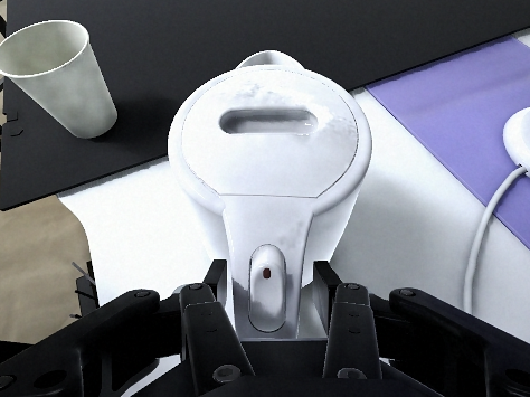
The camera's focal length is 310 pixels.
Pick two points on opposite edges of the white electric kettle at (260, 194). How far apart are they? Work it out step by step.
True span ≈ 11.7 cm
Opposite edges: (169, 155), (343, 231)
Span in the image = sqrt((343 - 169)^2 + (231 - 155)^2) = 190 px
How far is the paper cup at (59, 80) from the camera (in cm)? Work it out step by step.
True span ≈ 8.4 cm
Opposite edges: (39, 105), (90, 44)
Span in the image = sqrt((90 - 39)^2 + (105 - 44)^2) = 80 px
Depth = focal length * true span / span in the image = 310 * 8.4 / 80 = 32.5 cm
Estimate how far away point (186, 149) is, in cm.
17.9
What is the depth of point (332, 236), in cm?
20.2
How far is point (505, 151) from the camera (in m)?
0.36
